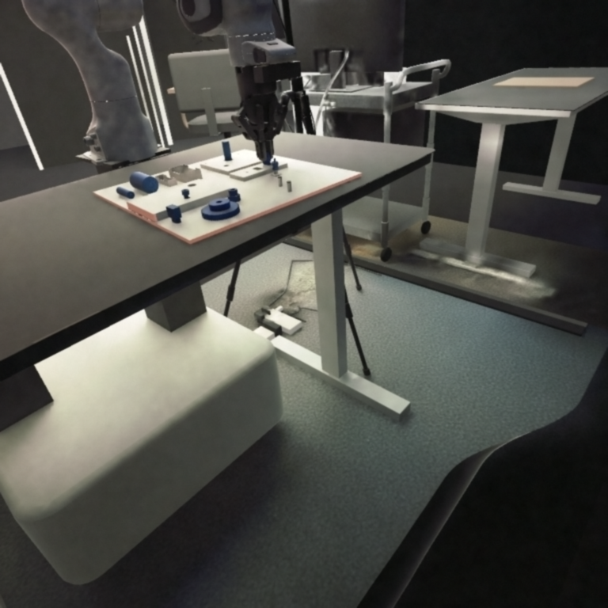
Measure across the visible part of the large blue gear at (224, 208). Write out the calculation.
Real size ≈ 6.1 cm
Endpoints: (201, 211), (238, 207)
Apparent size = √((238 − 201)² + (211 − 207)²) = 37 px
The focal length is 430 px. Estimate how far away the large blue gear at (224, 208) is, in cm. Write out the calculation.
Distance = focal length × real size / apparent size = 430 × 6.1 / 37 = 70.9 cm
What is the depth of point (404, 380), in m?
1.544
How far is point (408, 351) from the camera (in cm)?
167.8
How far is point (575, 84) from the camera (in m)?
2.046
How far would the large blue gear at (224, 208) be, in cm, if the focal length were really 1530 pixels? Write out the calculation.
Distance = focal length × real size / apparent size = 1530 × 6.1 / 37 = 252.2 cm
